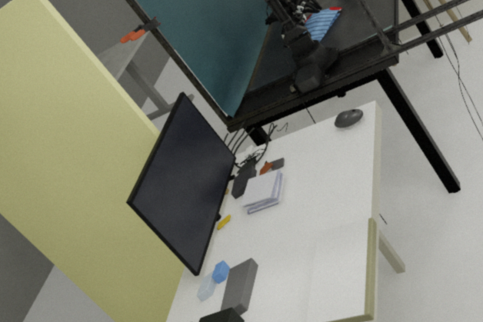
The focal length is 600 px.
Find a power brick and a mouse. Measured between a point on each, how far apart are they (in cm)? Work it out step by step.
Power brick: at (238, 182), depth ≈ 213.1 cm
Mouse: at (347, 117), depth ≈ 200.7 cm
Offset across the image ≈ 42.6 cm
Depth offset = 213.1 - 200.7 = 12.4 cm
Total distance = √(offset across the image² + depth offset²) = √(42.6² + 12.4²) = 44.4 cm
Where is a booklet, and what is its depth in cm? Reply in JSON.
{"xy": [264, 185], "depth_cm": 200.1}
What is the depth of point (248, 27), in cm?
301.2
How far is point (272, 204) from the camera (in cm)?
194.4
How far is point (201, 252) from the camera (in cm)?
189.6
